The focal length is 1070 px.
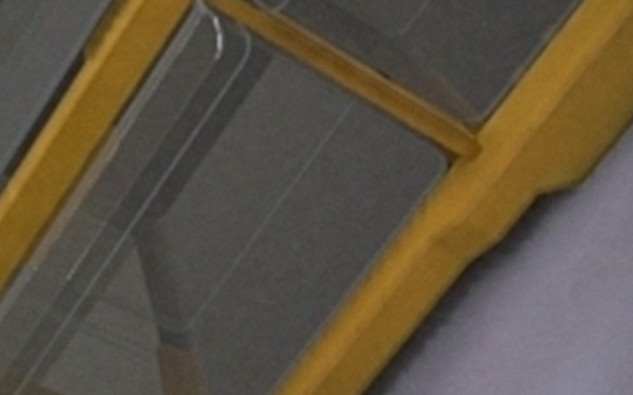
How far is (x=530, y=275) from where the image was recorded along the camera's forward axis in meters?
0.271

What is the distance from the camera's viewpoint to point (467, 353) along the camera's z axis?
0.277m

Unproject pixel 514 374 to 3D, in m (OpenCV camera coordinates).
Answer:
(0.047, 0.042, 0.260)

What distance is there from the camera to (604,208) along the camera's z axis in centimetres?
26.0

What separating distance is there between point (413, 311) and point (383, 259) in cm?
1.6

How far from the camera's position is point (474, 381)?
27.0 cm

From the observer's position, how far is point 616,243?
252 mm

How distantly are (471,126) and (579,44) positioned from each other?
0.119 ft

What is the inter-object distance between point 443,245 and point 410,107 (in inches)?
1.50

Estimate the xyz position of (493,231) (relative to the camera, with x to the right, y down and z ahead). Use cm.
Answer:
(4.4, 0.8, 26.9)

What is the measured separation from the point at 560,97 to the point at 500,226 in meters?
0.036

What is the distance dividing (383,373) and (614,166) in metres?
0.087

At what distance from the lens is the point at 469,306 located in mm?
285

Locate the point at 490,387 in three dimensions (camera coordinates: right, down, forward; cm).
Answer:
(4.2, 4.6, 26.5)

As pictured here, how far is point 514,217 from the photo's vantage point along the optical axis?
269 millimetres

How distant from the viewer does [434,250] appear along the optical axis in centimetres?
27.3

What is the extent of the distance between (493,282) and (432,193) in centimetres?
2.8

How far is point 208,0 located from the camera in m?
0.232
